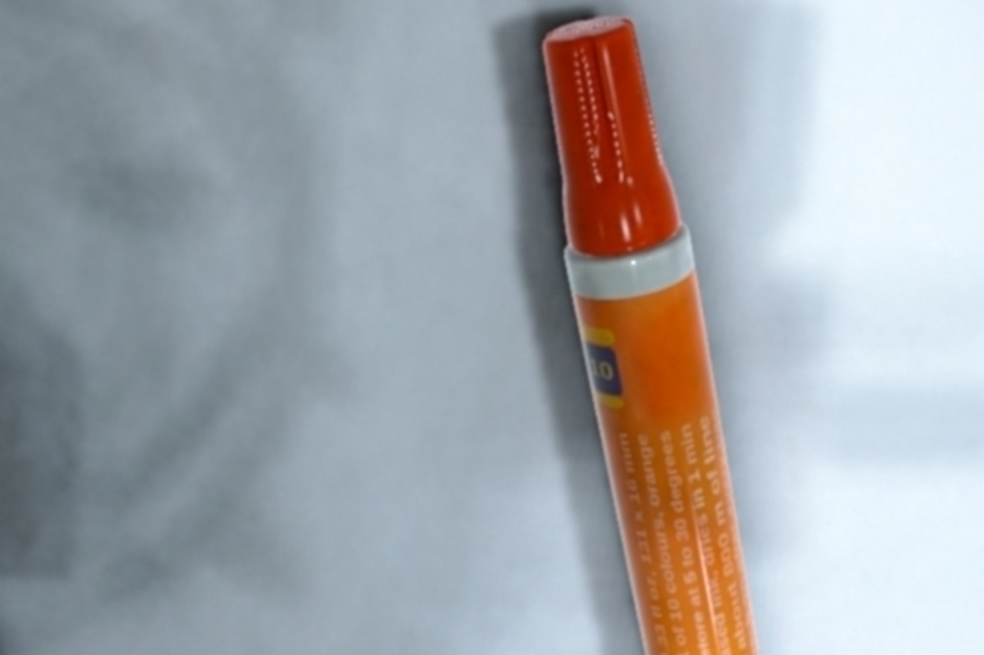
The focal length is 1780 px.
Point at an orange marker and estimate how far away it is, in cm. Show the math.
Position in the image: (685, 605)
Edges: (629, 571), (741, 549)
Apparent span = √((741 - 629)² + (571 - 549)²) = 114 px
Physical span ≈ 1.6 cm
Depth = focal length · physical span / apparent span = 1780 · 1.6 / 114 = 25.0 cm
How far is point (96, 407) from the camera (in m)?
0.26
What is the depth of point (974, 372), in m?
0.25
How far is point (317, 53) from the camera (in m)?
0.23
